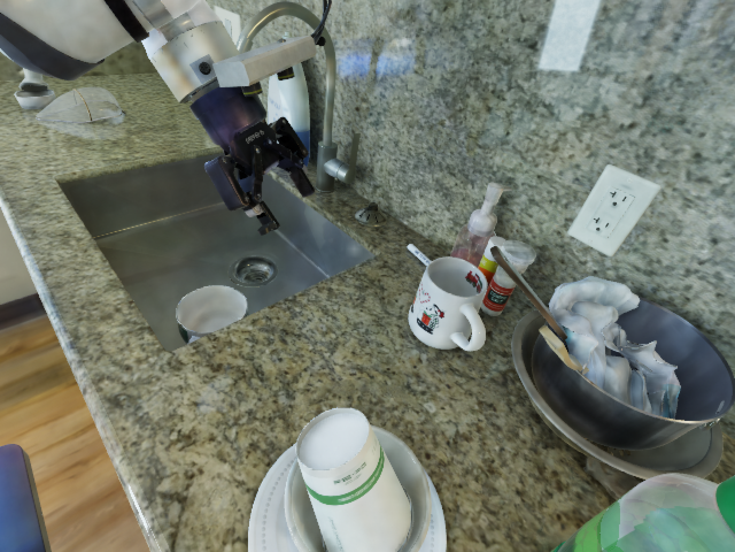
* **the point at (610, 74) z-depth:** 46.7 cm.
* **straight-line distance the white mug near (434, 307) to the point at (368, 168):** 43.0 cm.
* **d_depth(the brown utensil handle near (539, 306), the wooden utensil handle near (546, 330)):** 8.6 cm.
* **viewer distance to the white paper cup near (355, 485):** 28.7 cm.
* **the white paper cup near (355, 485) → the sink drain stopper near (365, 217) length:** 58.3 cm.
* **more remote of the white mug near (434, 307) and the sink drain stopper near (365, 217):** The sink drain stopper.
